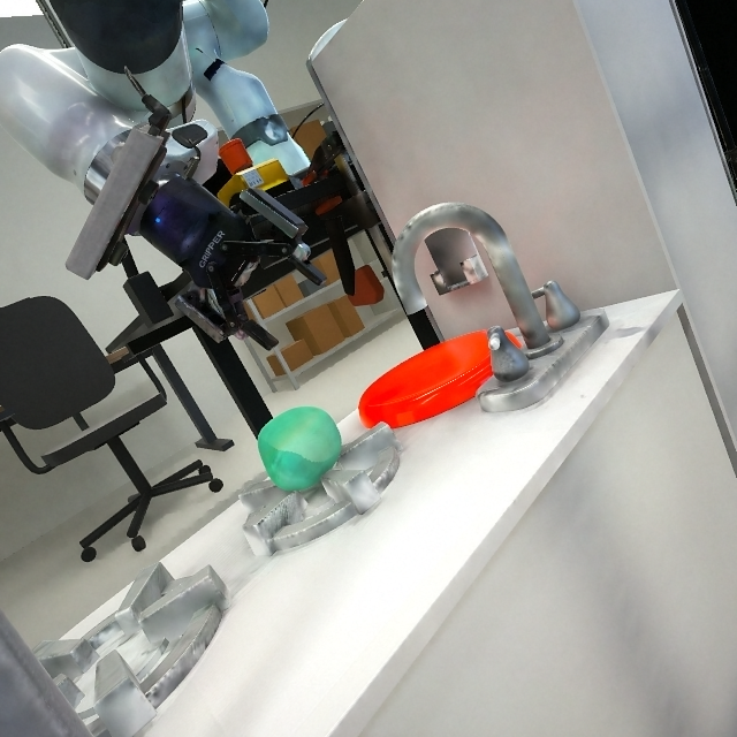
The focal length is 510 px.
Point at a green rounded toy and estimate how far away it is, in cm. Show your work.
Pixel: (303, 457)
Endpoints: (263, 466), (338, 428)
Size in the image = sqrt((338 - 263)^2 + (466 - 428)^2) = 84 px
Physical size ≈ 6.3 cm
Distance = focal length * physical size / size in the image = 510 * 6.3 / 84 = 38.2 cm
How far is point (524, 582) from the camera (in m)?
0.280
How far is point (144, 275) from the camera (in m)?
0.945
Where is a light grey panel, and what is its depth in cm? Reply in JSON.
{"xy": [328, 32], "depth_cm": 62.4}
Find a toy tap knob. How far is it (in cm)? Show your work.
Pixel: (561, 317)
Endpoints: (544, 283), (569, 327)
Size in the image = sqrt((569 - 544)^2 + (327 - 283)^2) = 51 px
Physical size ≈ 4.4 cm
Distance = focal length * physical size / size in the image = 510 * 4.4 / 51 = 44.0 cm
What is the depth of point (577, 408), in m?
0.332
